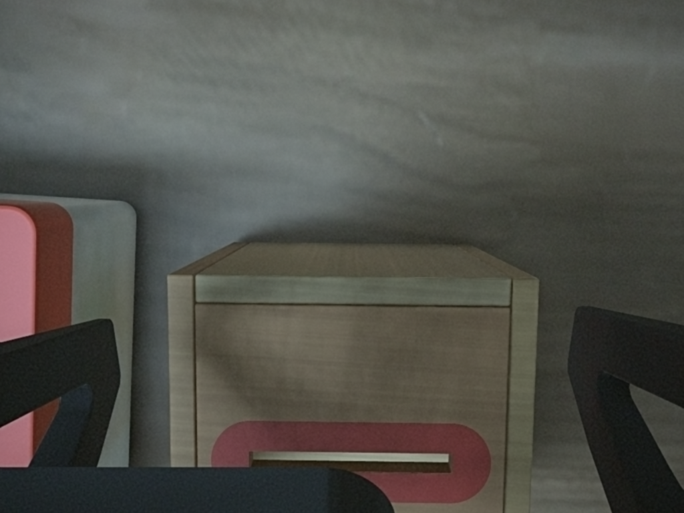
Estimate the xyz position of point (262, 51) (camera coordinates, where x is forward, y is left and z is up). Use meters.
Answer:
(0.232, 0.027, 0.069)

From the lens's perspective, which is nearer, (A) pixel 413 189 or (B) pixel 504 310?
(B) pixel 504 310

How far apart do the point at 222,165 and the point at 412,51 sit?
0.075 meters

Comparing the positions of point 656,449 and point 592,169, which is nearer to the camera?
point 656,449

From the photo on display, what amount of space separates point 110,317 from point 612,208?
171mm

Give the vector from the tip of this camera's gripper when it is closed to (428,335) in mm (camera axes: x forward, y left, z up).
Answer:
(19, -19, -1)

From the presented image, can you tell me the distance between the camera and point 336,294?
0.152m

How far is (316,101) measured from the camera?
234 mm

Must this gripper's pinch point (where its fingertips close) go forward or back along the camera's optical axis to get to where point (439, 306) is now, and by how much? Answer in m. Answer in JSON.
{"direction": "forward", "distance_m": 0.019}

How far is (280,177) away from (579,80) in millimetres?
106

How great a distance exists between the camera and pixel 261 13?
23.1 cm

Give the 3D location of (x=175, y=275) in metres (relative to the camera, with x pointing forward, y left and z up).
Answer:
(0.152, 0.037, -0.004)

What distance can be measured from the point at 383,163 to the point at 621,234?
85mm

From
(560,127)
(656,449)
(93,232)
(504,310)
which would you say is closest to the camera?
(656,449)

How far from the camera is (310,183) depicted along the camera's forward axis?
0.776 ft

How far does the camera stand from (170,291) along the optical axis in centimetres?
15.3

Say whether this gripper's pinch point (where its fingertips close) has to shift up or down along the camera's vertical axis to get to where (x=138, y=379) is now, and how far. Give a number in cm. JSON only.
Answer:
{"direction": "down", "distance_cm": 2.7}

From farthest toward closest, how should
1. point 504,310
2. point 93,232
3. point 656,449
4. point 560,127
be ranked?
point 560,127 > point 93,232 > point 504,310 > point 656,449

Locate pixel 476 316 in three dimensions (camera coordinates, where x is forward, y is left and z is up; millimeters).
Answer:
(152, -30, -13)

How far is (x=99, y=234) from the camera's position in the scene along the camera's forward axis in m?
0.202

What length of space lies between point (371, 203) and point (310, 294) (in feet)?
0.297

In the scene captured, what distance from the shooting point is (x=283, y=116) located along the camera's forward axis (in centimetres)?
23.4

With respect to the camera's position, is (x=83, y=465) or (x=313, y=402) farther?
(x=313, y=402)

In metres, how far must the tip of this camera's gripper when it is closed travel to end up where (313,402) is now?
0.027

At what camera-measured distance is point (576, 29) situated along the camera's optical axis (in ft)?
0.755

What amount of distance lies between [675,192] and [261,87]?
146 mm

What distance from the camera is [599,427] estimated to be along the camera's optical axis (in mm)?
118
